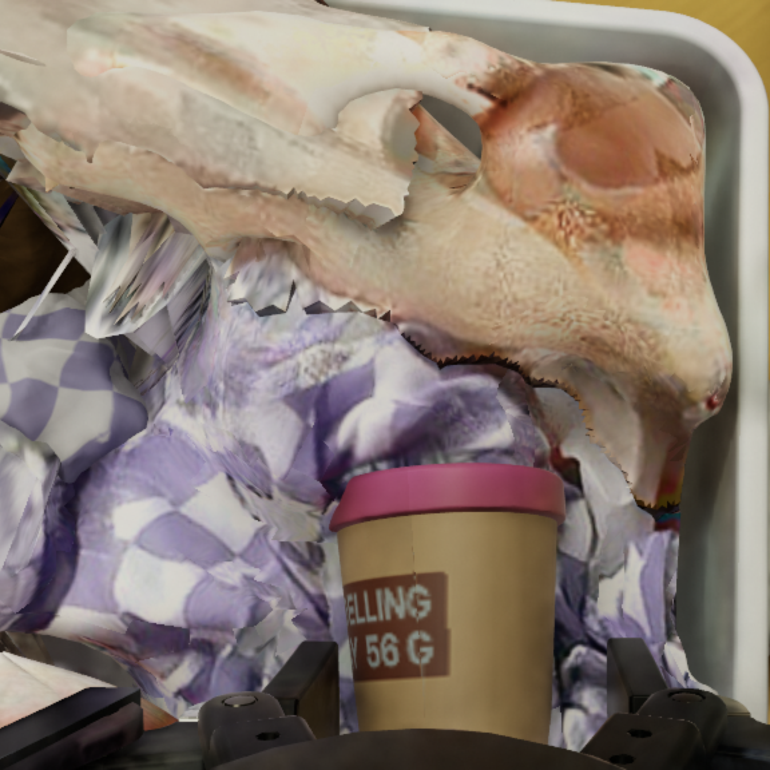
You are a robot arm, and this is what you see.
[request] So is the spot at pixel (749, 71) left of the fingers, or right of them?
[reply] Right.
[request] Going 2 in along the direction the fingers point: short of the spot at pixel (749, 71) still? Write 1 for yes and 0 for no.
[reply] 0
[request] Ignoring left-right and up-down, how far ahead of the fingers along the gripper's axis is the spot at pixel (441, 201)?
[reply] That'd be 16 mm.
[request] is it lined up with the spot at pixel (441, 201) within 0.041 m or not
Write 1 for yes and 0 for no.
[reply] 0
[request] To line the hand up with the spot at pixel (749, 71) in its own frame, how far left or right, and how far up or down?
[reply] It's 64 mm right and 135 mm up in the gripper's frame.
